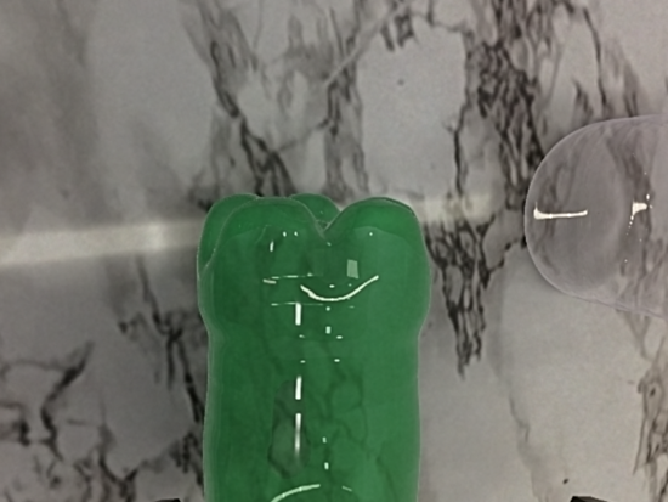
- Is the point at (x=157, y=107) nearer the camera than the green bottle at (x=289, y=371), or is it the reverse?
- Between the point at (x=157, y=107) and the green bottle at (x=289, y=371), the one closer to the camera is the green bottle at (x=289, y=371).
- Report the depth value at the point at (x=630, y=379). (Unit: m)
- The distance from the camera to the point at (x=630, y=379) is 0.222 m.
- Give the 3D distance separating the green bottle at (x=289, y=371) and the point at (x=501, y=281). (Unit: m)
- Between the green bottle at (x=289, y=371) and the point at (x=501, y=281), the distance is 0.114 m.
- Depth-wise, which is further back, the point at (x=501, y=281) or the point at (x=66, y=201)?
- Given the point at (x=501, y=281) and the point at (x=66, y=201), the farther one from the lens is the point at (x=501, y=281).
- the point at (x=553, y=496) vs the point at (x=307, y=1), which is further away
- Seen from the camera, of the point at (x=553, y=496) and the point at (x=307, y=1) the further one is the point at (x=553, y=496).
